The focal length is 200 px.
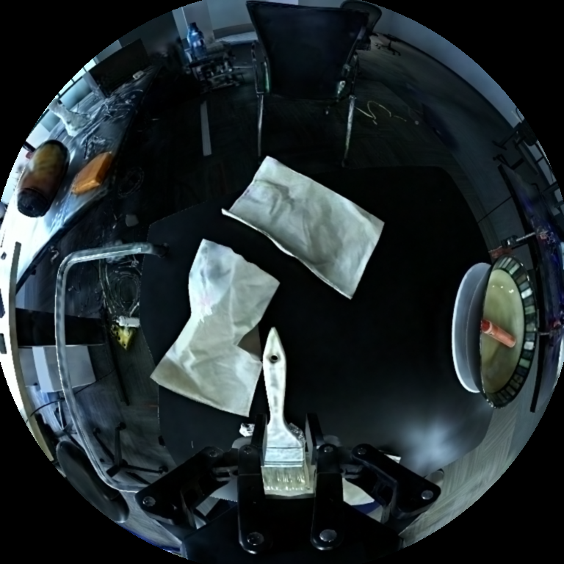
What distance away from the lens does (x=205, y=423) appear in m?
0.173

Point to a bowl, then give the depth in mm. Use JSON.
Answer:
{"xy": [507, 304], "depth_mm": 170}

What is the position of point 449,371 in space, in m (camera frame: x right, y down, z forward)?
(0.214, 0.114, 0.178)

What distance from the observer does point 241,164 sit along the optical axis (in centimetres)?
106.9

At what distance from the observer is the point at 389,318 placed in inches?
7.61

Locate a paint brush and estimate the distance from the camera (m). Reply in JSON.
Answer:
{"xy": [290, 471], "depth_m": 0.147}

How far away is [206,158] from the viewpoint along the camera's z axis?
109.1 cm

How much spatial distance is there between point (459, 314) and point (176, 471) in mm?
302

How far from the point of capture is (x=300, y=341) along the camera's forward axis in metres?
0.191

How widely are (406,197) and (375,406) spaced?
0.263m

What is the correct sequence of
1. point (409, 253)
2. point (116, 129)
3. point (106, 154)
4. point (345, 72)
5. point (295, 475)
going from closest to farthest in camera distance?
point (295, 475) → point (409, 253) → point (106, 154) → point (116, 129) → point (345, 72)

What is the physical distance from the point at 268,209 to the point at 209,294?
109 millimetres

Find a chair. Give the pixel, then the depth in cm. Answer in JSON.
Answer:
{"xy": [313, 62], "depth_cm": 47.9}

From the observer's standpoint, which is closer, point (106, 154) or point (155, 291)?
point (155, 291)

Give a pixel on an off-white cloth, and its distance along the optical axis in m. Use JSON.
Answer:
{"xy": [324, 218], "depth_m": 0.211}

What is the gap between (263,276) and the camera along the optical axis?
177 mm

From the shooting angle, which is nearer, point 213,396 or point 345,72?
point 213,396

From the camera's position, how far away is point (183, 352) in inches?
7.09

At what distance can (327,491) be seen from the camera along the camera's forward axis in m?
0.051

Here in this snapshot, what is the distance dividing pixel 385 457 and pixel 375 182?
11.16 inches

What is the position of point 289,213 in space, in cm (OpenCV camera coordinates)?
(0.8, -7.4, 21.0)
